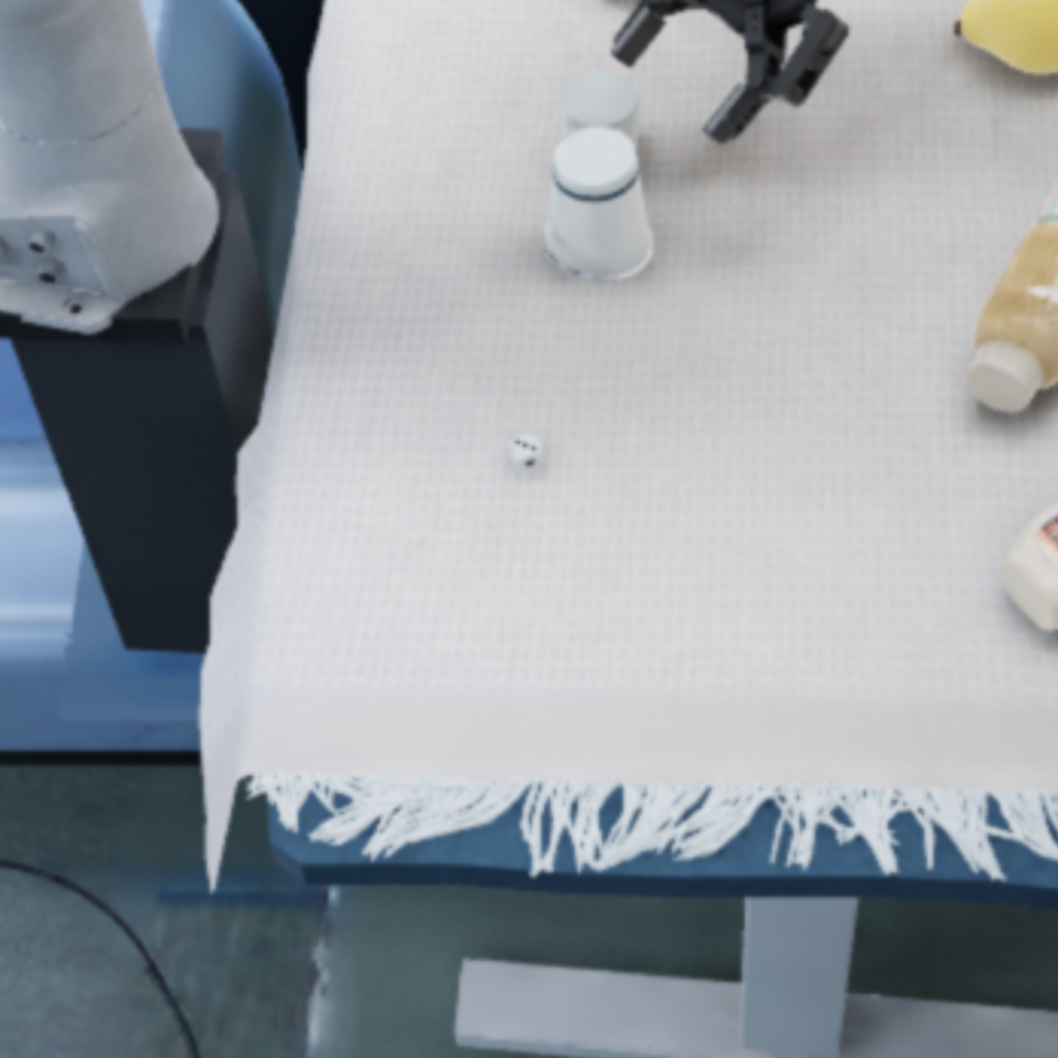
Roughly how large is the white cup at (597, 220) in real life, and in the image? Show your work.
True size ≈ 10.2 cm
Opposite edges: (597, 125), (597, 278)
Size in the image = 278 − 125 = 153 px
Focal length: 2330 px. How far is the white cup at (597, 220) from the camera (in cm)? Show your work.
Depth = focal length × true size ÷ size in the image = 2330 × 10.2 ÷ 153 = 155.3 cm
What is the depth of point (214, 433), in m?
1.653
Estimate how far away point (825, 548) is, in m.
1.381
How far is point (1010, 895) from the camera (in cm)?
125.0
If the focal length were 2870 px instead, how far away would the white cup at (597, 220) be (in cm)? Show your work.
Depth = focal length × true size ÷ size in the image = 2870 × 10.2 ÷ 153 = 191.3 cm
